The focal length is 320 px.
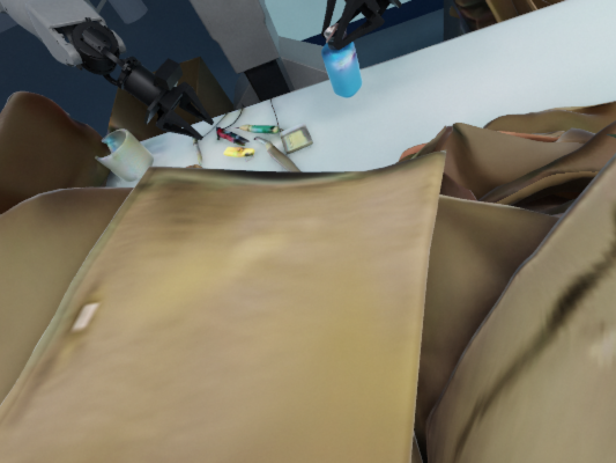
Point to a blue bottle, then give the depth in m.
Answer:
[351,81], 0.557 m

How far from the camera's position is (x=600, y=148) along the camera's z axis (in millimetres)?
293

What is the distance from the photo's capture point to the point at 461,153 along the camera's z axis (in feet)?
1.08

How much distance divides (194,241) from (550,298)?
230mm

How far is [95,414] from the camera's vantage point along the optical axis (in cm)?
19.1

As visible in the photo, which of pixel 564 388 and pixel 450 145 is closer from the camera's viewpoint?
pixel 564 388

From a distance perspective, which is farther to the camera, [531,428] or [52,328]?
[52,328]

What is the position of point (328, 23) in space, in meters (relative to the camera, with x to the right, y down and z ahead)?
(0.035, -0.330, 0.509)

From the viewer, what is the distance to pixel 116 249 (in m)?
0.26

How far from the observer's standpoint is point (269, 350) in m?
0.18

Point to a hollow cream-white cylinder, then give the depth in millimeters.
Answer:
(128,154), 745 millimeters

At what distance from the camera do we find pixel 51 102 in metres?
0.70

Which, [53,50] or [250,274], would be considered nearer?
[250,274]

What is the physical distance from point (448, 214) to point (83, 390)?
11.28 inches

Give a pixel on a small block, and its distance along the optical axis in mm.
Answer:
(298, 137), 651 mm

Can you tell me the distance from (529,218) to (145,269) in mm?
299

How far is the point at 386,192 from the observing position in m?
0.22

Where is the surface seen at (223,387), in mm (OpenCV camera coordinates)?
(-46, 85, 179)

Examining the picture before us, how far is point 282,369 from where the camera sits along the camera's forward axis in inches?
6.84

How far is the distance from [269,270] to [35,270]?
20.8cm
